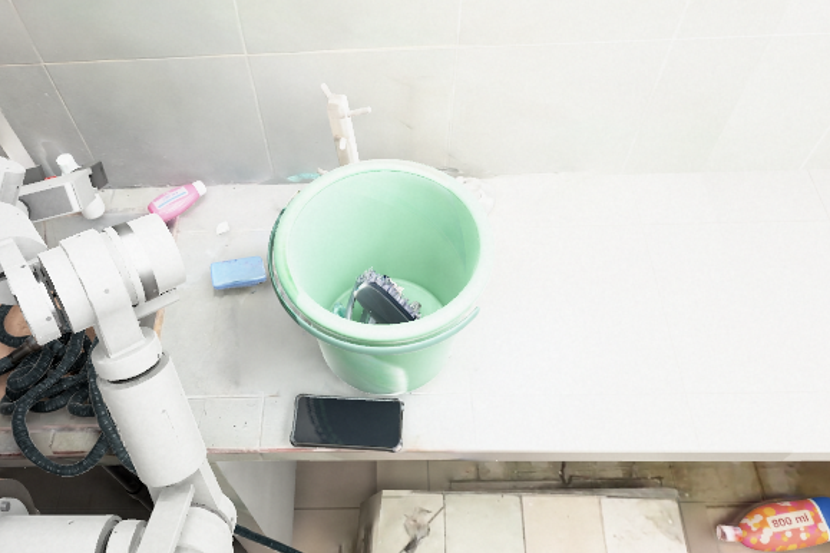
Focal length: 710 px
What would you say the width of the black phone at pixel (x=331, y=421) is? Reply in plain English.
Side to side, the width of the black phone at pixel (x=331, y=421) is about 8.8 cm.

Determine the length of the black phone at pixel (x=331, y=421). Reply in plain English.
Along its longest axis, the black phone at pixel (x=331, y=421) measures 17.9 cm.

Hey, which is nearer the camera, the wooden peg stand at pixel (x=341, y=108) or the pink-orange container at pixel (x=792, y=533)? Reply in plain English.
Weighing the wooden peg stand at pixel (x=341, y=108) against the pink-orange container at pixel (x=792, y=533) for camera distance, the nearer is the wooden peg stand.

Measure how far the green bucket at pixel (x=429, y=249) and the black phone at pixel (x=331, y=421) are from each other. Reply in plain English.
distance from the green bucket at pixel (x=429, y=249) to the black phone at pixel (x=331, y=421) is roughly 32.7 cm

